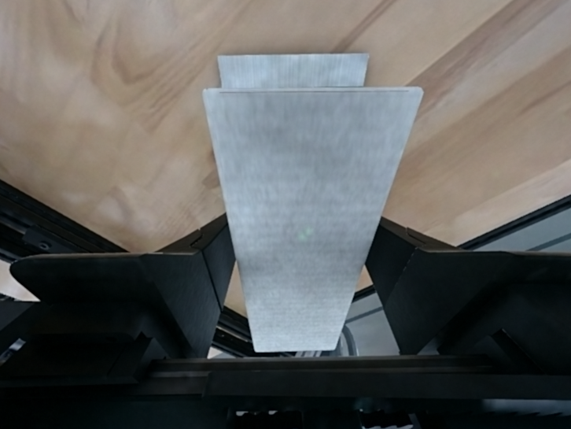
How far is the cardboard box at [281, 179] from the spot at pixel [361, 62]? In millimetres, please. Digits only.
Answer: 98
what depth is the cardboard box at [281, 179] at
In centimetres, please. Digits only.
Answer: 6.2
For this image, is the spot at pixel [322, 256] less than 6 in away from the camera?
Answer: Yes
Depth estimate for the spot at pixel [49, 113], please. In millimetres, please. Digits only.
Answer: 122
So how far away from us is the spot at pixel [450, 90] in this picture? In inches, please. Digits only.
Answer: 5.0
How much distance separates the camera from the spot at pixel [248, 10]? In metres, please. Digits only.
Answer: 0.102
